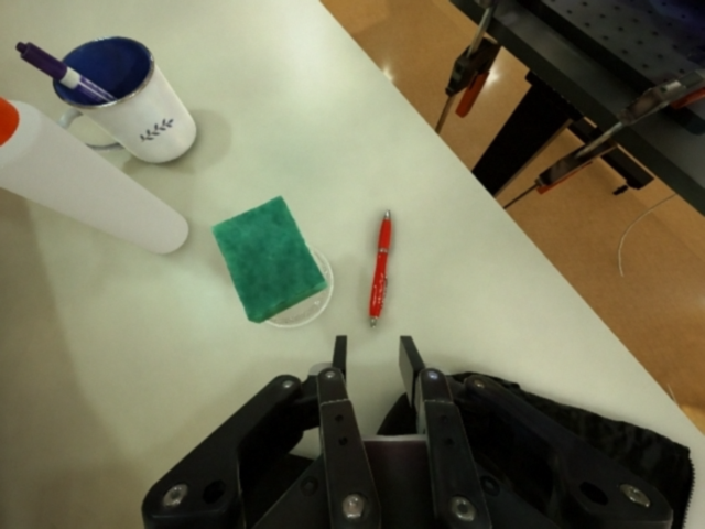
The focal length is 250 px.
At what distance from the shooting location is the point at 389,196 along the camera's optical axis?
314 mm

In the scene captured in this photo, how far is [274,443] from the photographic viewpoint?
4.15 inches

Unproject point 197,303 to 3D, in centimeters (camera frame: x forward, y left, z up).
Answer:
(27.4, 16.9, -4.3)

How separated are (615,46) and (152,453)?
2.037 feet

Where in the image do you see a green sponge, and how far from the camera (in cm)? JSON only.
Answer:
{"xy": [293, 274], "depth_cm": 18.1}

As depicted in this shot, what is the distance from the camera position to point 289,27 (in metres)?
0.40

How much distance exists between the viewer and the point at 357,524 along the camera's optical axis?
0.183 feet

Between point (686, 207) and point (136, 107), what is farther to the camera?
point (686, 207)

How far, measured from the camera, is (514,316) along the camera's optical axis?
273mm

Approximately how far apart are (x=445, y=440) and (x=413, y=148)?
33.6cm

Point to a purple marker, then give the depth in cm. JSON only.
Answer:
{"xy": [91, 95], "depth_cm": 26.3}

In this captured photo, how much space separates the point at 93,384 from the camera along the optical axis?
25.0 centimetres

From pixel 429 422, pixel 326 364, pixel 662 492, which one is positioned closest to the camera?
pixel 429 422

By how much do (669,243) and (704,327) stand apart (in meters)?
0.37

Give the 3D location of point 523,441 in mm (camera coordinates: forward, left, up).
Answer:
(88, -60, -62)

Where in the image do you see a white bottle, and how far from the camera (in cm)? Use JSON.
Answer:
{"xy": [39, 163], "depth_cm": 15.6}

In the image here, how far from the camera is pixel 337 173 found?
0.32 meters

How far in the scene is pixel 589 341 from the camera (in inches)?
10.51

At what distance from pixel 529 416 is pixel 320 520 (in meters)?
0.08

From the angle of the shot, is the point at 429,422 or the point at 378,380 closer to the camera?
the point at 429,422

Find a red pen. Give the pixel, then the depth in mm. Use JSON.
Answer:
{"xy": [375, 291], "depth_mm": 267}
